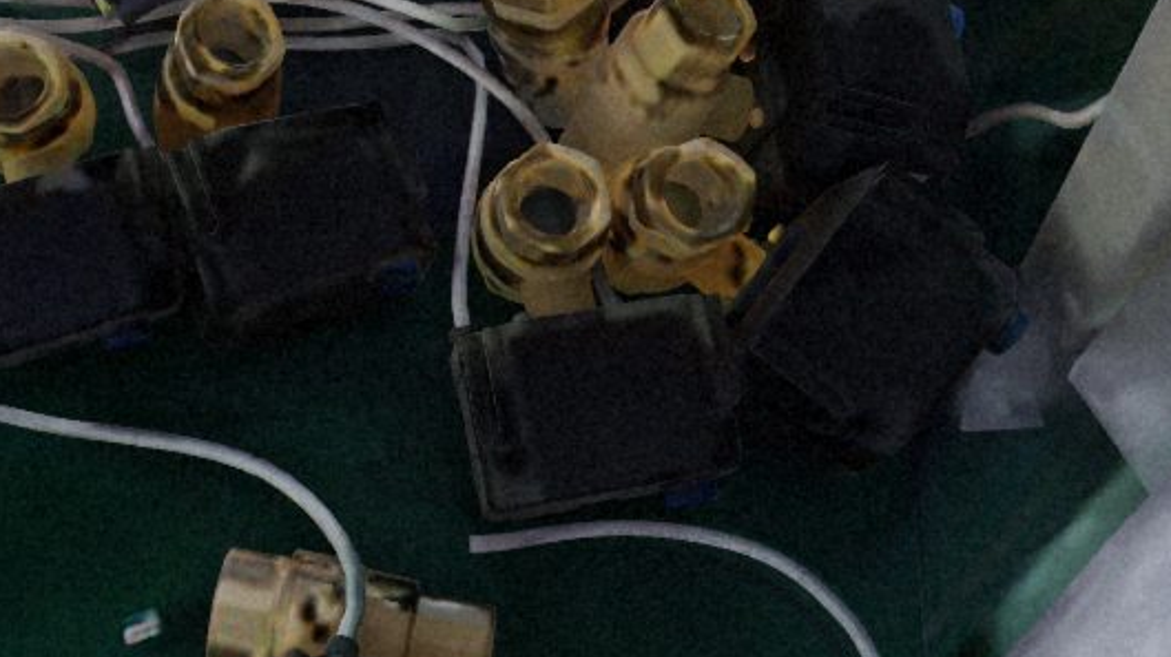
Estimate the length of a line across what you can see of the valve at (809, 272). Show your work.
Real span ≈ 8.6 cm
Endpoints: (691, 141), (933, 409)
Span in the image = √((933 − 691)² + (409 − 141)²) = 361 px
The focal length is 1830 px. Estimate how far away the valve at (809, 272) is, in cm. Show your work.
Distance from the camera = focal length × real span / span in the image = 1830 × 8.6 / 361 = 43.6 cm
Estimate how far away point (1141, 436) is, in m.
0.443
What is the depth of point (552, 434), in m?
0.437
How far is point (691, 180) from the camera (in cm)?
47.5
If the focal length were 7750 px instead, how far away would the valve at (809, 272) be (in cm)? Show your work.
Distance from the camera = focal length × real span / span in the image = 7750 × 8.6 / 361 = 184.6 cm
